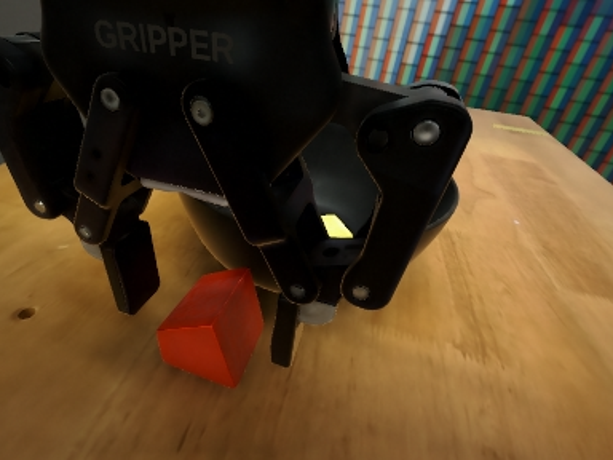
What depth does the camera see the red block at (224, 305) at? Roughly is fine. 14 cm
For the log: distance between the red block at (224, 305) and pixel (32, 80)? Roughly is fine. 10 cm
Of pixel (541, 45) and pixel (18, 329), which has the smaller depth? pixel (18, 329)
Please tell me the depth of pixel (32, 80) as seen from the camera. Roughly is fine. 9 cm
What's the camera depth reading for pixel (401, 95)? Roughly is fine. 8 cm
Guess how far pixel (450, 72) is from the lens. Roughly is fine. 81 cm
